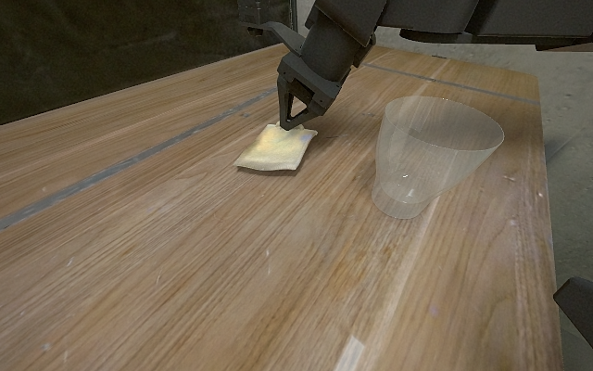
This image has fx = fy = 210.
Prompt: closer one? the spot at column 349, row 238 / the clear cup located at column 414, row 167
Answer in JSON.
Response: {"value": "clear cup located at column 414, row 167"}

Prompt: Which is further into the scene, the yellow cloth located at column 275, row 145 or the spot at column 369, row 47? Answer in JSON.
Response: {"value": "yellow cloth located at column 275, row 145"}

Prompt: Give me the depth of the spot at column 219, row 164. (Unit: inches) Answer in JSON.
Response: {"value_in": 11.6}

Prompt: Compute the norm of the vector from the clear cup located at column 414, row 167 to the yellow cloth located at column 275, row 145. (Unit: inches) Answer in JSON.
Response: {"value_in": 7.1}

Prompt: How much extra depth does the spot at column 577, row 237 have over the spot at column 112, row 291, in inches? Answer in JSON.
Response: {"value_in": 20.8}

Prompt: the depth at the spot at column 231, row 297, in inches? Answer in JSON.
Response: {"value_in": 7.0}

